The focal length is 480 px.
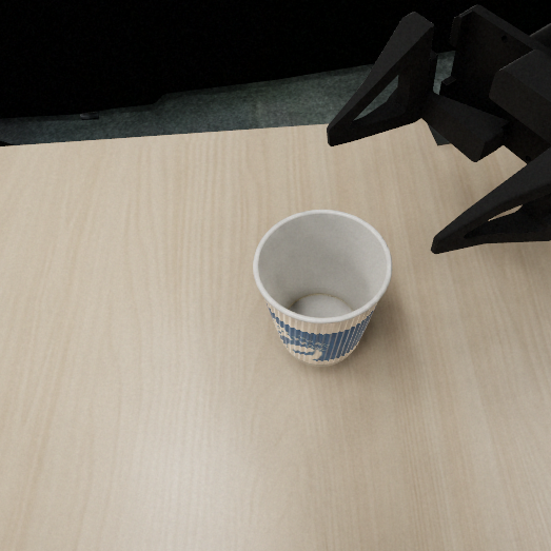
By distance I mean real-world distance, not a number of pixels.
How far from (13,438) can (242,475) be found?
16.3 centimetres

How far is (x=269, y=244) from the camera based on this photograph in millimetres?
291

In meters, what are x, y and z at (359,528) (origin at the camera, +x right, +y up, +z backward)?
(0.050, -0.150, -0.281)

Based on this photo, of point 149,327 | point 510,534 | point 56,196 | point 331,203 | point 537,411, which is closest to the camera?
point 510,534

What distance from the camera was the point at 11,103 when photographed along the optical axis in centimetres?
141.9

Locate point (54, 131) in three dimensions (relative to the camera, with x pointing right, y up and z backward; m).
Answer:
(-0.683, 0.444, -1.461)

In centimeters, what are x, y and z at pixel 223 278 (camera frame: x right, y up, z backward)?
(-4.2, -0.3, -38.2)

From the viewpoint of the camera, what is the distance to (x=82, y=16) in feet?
3.982

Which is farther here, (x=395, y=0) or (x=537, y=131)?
(x=395, y=0)

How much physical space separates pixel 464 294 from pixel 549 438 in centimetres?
11.0

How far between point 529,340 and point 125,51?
1311 mm

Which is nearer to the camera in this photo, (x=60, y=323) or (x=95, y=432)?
(x=95, y=432)

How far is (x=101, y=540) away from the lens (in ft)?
0.938

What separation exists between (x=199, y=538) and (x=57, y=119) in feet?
4.959

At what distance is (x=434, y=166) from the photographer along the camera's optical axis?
43.0cm

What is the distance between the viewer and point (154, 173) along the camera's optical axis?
0.451 metres

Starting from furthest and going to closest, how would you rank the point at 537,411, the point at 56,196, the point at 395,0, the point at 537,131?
the point at 395,0
the point at 56,196
the point at 537,411
the point at 537,131

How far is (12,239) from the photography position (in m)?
0.419

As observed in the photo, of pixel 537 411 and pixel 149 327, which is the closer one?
pixel 537 411

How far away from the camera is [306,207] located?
1.365 ft

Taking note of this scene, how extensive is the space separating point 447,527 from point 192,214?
30.1 cm

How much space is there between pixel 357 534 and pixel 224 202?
10.94 inches

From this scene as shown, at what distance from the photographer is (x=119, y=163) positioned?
0.461 metres
